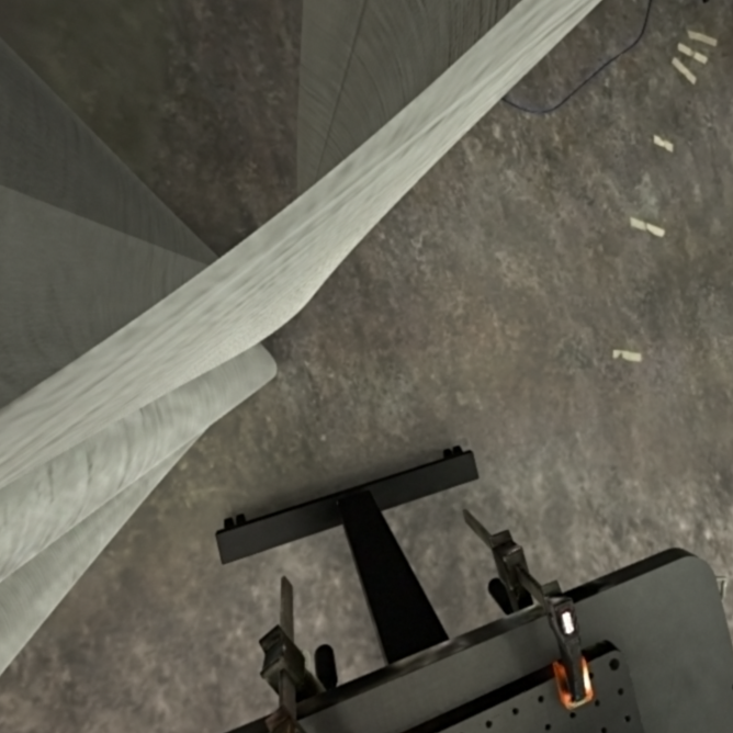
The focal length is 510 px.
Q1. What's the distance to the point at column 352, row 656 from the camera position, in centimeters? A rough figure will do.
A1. 138

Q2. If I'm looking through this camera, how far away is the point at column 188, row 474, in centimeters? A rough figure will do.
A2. 128

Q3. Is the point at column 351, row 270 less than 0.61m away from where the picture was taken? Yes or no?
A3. no

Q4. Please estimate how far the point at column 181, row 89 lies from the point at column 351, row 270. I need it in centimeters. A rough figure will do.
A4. 60

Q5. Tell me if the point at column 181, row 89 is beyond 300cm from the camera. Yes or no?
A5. no

